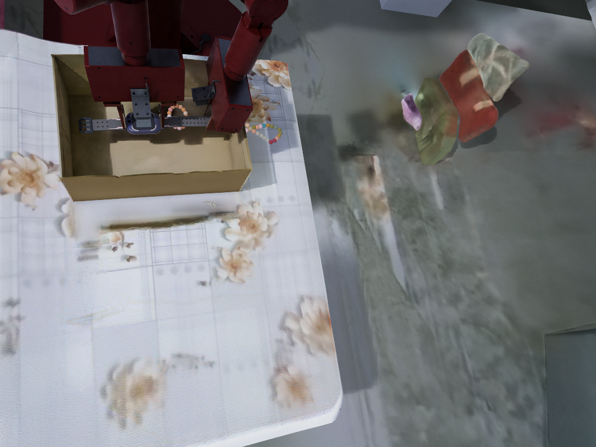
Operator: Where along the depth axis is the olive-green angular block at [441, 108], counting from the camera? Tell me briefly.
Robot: Depth: 60.1 inches.
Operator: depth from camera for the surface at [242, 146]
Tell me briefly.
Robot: Somewhere near 29.6 inches.
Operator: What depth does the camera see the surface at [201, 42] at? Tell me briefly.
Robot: The surface at [201, 42] sits about 45.7 inches away.
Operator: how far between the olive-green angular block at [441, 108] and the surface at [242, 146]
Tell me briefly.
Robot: I get 42.0 inches.
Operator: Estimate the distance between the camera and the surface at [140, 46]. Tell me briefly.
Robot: It's 21.7 inches away.
